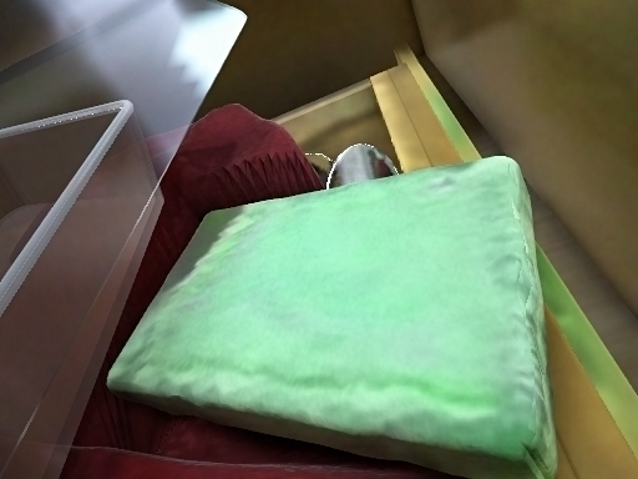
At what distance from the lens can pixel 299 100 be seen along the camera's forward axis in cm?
41.9

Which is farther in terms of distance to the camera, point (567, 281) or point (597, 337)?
point (567, 281)

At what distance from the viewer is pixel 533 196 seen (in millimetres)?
223

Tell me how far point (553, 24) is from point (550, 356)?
0.333 feet

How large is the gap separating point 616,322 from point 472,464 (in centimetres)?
11.6

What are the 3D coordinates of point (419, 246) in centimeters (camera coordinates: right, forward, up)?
(2.1, 10.5, -0.1)

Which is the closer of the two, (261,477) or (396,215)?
(261,477)

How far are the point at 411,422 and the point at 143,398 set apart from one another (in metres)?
0.073

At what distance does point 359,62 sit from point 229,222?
11.26 inches

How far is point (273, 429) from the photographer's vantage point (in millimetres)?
101

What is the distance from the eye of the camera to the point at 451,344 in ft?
0.274

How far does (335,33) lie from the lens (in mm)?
388

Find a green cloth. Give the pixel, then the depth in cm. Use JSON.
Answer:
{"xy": [400, 324], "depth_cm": 9.1}

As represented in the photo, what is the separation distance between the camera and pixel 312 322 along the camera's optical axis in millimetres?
104

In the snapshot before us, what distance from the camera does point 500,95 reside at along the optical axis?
8.86 inches

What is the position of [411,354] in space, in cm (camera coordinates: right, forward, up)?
(1.6, 8.5, -2.0)

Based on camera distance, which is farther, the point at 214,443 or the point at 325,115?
the point at 325,115

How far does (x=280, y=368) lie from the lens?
0.100 meters
